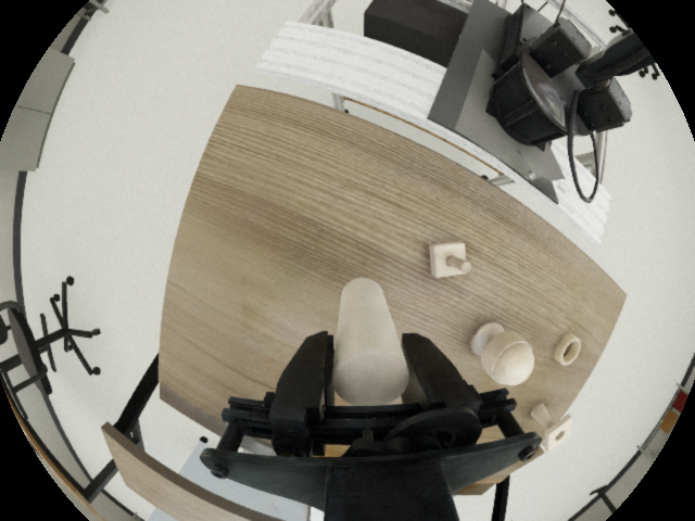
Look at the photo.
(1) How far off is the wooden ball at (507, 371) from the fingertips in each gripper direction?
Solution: right: 5.0 inches, down: 2.4 inches, forward: 1.8 inches
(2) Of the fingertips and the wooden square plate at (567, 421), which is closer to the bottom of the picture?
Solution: the wooden square plate at (567, 421)
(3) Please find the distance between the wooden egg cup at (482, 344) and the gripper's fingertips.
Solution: 7.2 inches
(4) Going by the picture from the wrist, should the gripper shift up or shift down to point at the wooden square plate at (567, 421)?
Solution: down
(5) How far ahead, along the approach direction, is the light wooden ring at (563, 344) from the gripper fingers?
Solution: 3.9 inches
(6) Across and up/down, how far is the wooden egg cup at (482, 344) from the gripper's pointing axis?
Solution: right: 5.3 inches, down: 2.7 inches
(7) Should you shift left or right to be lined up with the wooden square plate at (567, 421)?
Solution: right
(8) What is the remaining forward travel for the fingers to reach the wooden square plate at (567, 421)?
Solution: 1.5 inches
